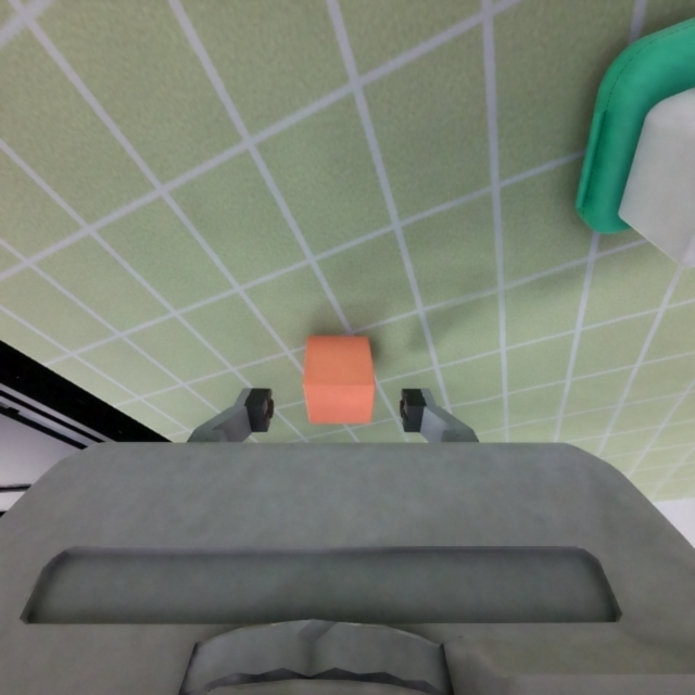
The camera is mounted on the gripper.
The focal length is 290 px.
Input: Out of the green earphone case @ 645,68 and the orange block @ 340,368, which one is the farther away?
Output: The orange block.
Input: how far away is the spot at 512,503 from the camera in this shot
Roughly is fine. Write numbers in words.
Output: Nine centimetres.
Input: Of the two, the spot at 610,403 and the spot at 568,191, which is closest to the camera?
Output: The spot at 568,191.
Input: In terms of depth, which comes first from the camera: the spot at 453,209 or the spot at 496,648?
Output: The spot at 496,648.
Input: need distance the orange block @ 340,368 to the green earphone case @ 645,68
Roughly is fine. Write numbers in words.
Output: Thirteen centimetres.
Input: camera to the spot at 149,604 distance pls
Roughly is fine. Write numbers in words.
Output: Seven centimetres.
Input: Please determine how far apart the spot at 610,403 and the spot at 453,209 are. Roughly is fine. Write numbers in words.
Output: Twenty centimetres.
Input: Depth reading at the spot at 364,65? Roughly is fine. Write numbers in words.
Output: Nine centimetres.
